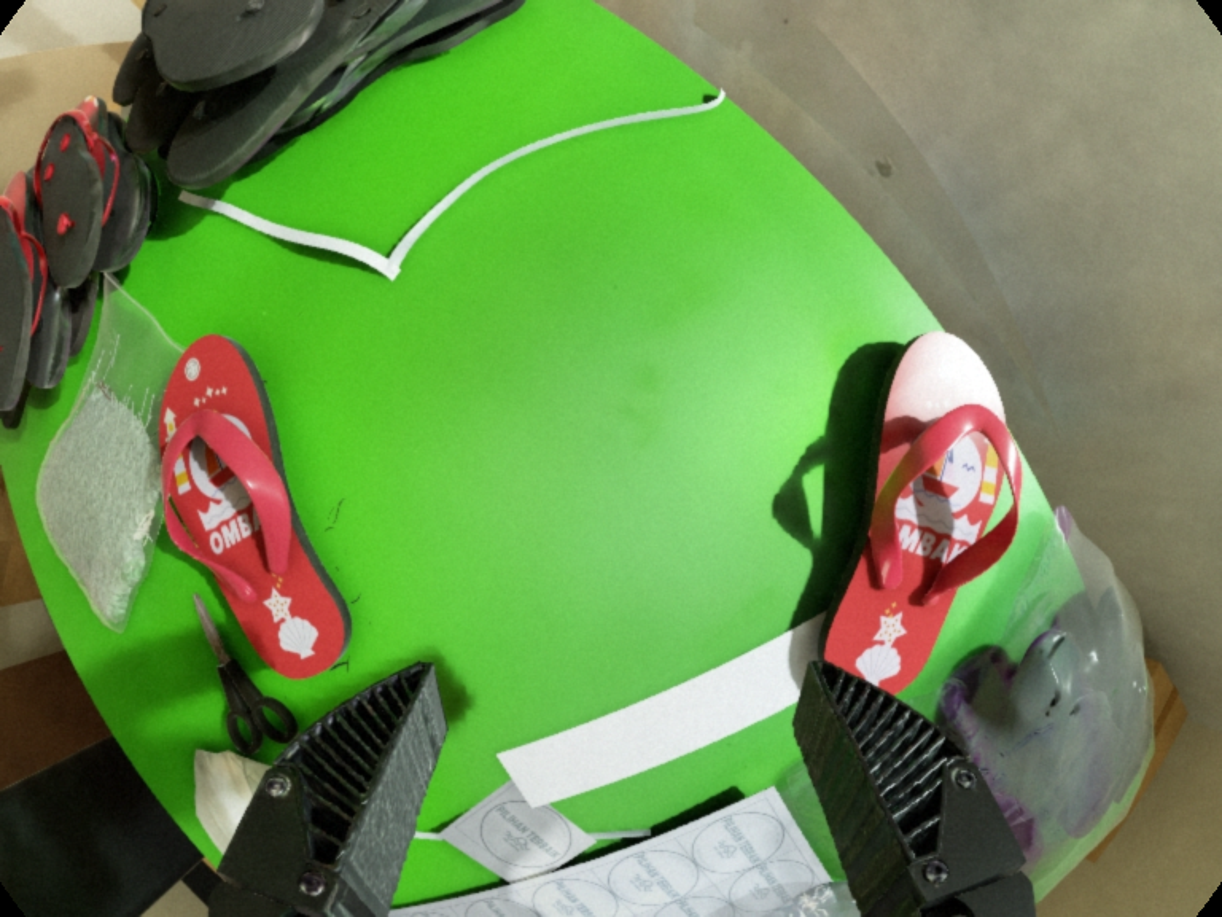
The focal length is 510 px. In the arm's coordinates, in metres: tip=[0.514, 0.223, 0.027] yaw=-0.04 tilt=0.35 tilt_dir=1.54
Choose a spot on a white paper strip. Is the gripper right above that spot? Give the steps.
White paper strip: pixel (753, 683)
Where the gripper would land: (617, 598)
Offset right in the image ≈ 0.062 m
Offset up in the image ≈ -0.043 m
Image right, in the arm's axes = (cos(yaw), sin(yaw)) = (cos(-0.04), sin(-0.04)) = (0.999, -0.040)
Image up, in the arm's axes = (-sin(yaw), cos(yaw)) = (0.040, 0.999)
Move = offset right · image right + offset up · image up = 0.062 · (0.999, -0.040) + (-0.043) · (0.040, 0.999) = (0.060, -0.045) m
Target = tip + move = (0.514, 0.223) + (0.060, -0.045) = (0.574, 0.178) m
Length of the move = √(0.060² + (-0.045)²) = 0.075 m
Lined up (within 0.02 m)? 0.075 ≥ 0.02, so no
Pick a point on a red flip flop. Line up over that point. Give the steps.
Red flip flop: pixel (242, 542)
Where the gripper would land: (617, 598)
Offset right in the image ≈ -0.178 m
Offset up in the image ≈ 0.019 m
Image right, in the arm's axes = (cos(yaw), sin(yaw)) = (cos(-0.04), sin(-0.04)) = (0.999, -0.040)
Image up, in the arm's axes = (-sin(yaw), cos(yaw)) = (0.040, 0.999)
Move = offset right · image right + offset up · image up = -0.178 · (0.999, -0.040) + 0.019 · (0.040, 0.999) = (-0.177, 0.026) m
Target = tip + move = (0.514, 0.223) + (-0.177, 0.026) = (0.337, 0.249) m
Length of the move = √((-0.177)² + 0.026²) = 0.179 m
Lined up before the move (within 0.02 m)? 0.179 ≥ 0.02, so no
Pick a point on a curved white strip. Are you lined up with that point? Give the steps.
Curved white strip: pixel (398, 257)
Where the gripper would land: (617, 598)
Offset right in the image ≈ -0.104 m
Offset up in the image ≈ 0.155 m
Image right, in the arm's axes = (cos(yaw), sin(yaw)) = (cos(-0.04), sin(-0.04)) = (0.999, -0.040)
Image up, in the arm's axes = (-sin(yaw), cos(yaw)) = (0.040, 0.999)
Move = offset right · image right + offset up · image up = -0.104 · (0.999, -0.040) + 0.155 · (0.040, 0.999) = (-0.098, 0.159) m
Target = tip + move = (0.514, 0.223) + (-0.098, 0.159) = (0.416, 0.382) m
Length of the move = √((-0.098)² + 0.159²) = 0.187 m
Lined up (within 0.02 m)? 0.187 ≥ 0.02, so no
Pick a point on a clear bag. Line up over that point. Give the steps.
Clear bag: pixel (96, 494)
Where the gripper would land: (617, 598)
Offset right in the image ≈ -0.318 m
Offset up in the image ≈ 0.036 m
Image right, in the arm's axes = (cos(yaw), sin(yaw)) = (cos(-0.04), sin(-0.04)) = (0.999, -0.040)
Image up, in the arm's axes = (-sin(yaw), cos(yaw)) = (0.040, 0.999)
Move = offset right · image right + offset up · image up = -0.318 · (0.999, -0.040) + 0.036 · (0.040, 0.999) = (-0.316, 0.049) m
Target = tip + move = (0.514, 0.223) + (-0.316, 0.049) = (0.198, 0.272) m
Length of the move = √((-0.316)² + 0.049²) = 0.320 m
Lined up before the move (within 0.02 m)? 0.320 ≥ 0.02, so no
